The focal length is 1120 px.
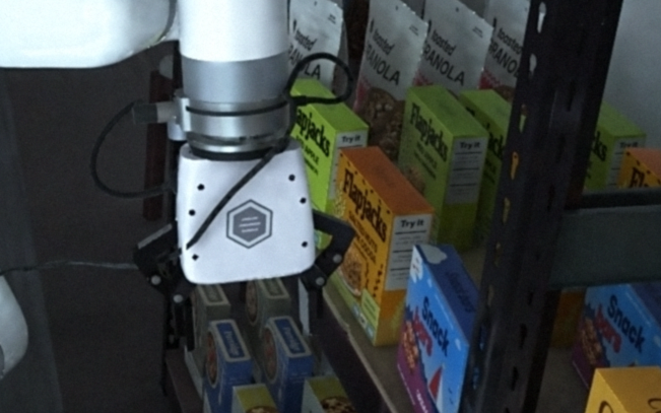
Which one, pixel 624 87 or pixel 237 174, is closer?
pixel 237 174

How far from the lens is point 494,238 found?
0.822 metres

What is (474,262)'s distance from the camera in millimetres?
1303

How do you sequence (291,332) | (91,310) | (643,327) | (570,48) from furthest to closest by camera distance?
(91,310)
(291,332)
(643,327)
(570,48)

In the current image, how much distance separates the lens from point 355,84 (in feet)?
5.896

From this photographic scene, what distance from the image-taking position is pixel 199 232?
797 millimetres

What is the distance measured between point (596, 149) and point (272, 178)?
0.627 meters

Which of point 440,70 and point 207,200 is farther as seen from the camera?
point 440,70

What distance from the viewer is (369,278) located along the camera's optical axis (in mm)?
1123

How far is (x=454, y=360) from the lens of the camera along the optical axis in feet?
3.026

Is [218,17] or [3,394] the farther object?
[3,394]

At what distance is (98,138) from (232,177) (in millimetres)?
128

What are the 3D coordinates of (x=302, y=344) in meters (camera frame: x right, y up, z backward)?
(-0.049, -0.235, -1.909)

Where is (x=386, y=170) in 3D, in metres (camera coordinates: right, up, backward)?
(0.057, 0.036, -1.139)

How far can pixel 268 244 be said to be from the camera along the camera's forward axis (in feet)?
2.706

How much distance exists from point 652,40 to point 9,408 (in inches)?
53.93

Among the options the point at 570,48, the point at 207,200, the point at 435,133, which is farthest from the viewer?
the point at 435,133

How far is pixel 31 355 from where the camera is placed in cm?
229.1

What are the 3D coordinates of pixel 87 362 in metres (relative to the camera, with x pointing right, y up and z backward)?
(-0.501, -0.323, -2.289)

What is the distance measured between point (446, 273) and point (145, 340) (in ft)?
4.907

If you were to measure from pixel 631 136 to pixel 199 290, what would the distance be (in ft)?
3.171

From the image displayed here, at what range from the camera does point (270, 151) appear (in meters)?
0.779

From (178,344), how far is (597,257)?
1.524 metres
